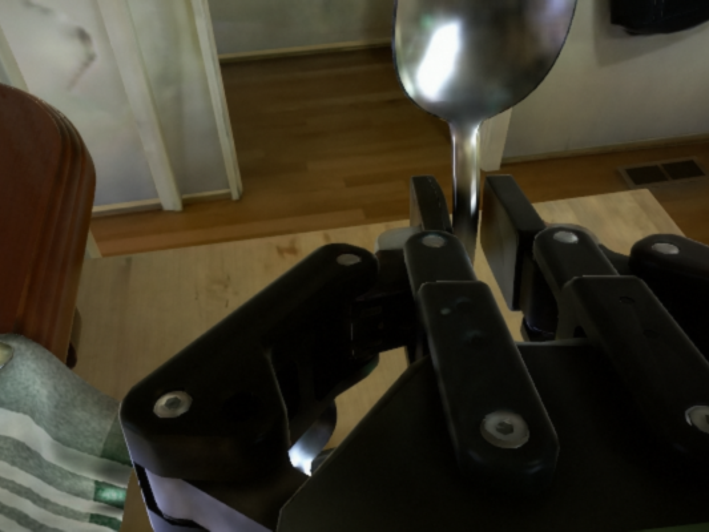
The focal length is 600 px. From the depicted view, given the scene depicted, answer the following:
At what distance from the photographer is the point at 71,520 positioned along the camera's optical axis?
0.915ft

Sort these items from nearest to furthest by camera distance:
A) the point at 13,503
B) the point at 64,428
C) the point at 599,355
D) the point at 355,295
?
the point at 599,355
the point at 355,295
the point at 13,503
the point at 64,428

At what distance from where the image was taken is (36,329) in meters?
0.333

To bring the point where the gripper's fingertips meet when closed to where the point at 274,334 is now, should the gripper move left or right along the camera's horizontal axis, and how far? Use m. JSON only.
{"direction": "left", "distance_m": 0.043}

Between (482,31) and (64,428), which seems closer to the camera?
(482,31)

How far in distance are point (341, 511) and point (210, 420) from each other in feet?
0.074

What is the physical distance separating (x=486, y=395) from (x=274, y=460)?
31 mm

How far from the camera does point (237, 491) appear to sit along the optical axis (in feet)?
0.271

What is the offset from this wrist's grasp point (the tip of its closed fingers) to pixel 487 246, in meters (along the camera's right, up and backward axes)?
(0.007, -0.012, 0.005)

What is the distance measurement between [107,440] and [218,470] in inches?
10.38

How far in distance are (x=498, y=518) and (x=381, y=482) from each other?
0.047 feet

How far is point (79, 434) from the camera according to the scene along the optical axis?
1.015 ft

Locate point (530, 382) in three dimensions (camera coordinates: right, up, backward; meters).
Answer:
(0.024, -0.016, -0.082)

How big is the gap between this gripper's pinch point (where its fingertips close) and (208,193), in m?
1.954

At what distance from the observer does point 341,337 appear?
0.123 meters

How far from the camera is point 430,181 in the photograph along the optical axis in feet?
0.522

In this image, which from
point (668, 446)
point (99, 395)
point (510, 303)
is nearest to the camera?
point (668, 446)

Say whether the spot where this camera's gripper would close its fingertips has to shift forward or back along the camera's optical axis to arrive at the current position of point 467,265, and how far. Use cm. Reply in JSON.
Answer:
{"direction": "back", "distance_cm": 5.4}

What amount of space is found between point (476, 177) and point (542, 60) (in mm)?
32

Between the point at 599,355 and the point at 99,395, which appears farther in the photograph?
the point at 99,395

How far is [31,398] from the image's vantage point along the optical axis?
30.0cm

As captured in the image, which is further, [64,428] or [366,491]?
[64,428]

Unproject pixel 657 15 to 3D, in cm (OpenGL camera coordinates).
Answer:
(87.2, 72.1, -173.7)

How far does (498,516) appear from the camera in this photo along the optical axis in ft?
0.230

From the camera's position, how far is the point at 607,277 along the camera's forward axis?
0.341 ft

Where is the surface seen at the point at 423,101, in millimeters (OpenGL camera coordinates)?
(17, 41, -151)
